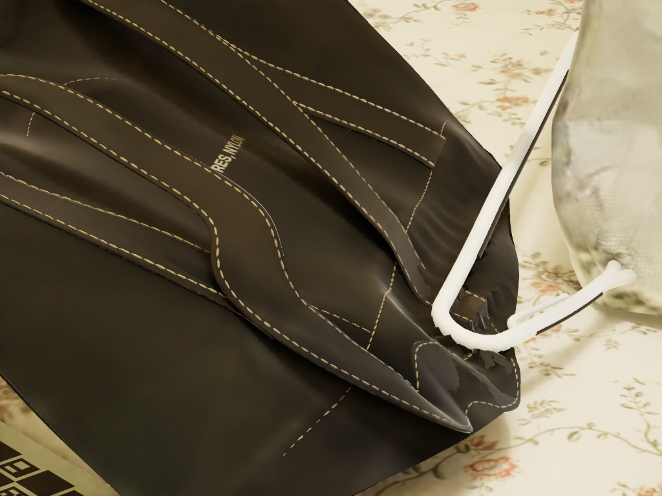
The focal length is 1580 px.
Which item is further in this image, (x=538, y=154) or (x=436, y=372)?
(x=538, y=154)

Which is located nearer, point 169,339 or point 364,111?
point 169,339

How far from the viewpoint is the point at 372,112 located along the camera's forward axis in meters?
0.92

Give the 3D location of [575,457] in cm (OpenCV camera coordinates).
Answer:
(11.9, 10.2, 77.2)

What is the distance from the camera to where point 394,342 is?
71.9cm

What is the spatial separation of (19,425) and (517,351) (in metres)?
0.27

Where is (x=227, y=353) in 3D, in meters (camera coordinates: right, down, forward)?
(-0.044, 0.045, 0.670)

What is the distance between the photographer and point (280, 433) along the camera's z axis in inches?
26.57

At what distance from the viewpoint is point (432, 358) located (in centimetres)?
72.9

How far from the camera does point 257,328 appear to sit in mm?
678

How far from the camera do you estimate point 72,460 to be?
0.79m

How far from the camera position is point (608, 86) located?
33.24 inches

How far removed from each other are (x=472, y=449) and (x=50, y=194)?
245 mm

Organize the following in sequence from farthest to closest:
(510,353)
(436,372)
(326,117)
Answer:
(326,117) > (510,353) > (436,372)

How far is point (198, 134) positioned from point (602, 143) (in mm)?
217

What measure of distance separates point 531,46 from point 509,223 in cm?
37.8

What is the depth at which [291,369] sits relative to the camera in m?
0.68

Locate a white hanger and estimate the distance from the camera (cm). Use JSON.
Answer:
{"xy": [461, 337], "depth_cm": 77.0}
